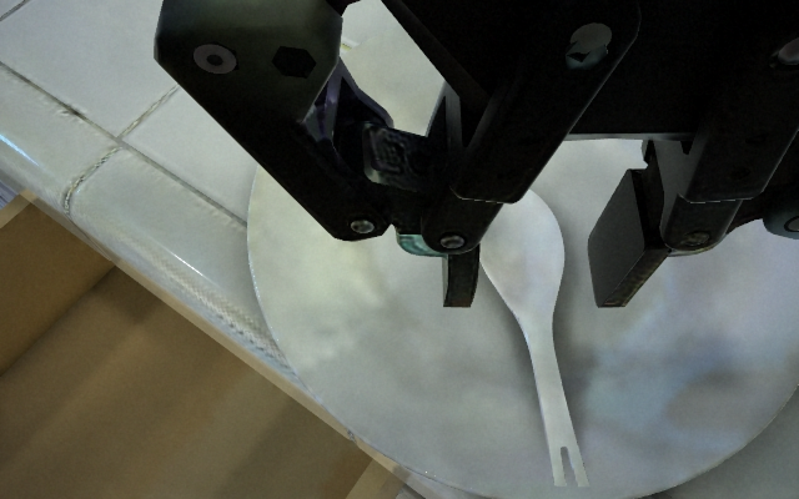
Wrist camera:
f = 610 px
Prompt: If the jaws kept going straight ahead, would they pass within 19 mm of the point at (x=393, y=333)? (yes/no)
Response: No.

Prompt: How much lateral travel brings the tool tip in line with the white utensil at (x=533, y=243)? (in millimetres)
Response: Right 14 mm.

Prompt: For the TCP to reach the point at (x=84, y=187), what translation is needed in the TCP frame? (in millimetres)
Response: Left 175 mm, up 74 mm and forward 63 mm.

Prompt: Figure out the distance from the fingertips to the point at (x=629, y=480). (in millimetres)
Response: 71 mm.

Prompt: Up or down, and how much, to bring the fingers in line with the white utensil in the wrist camera picture? (in millimetres)
Response: Up 39 mm.

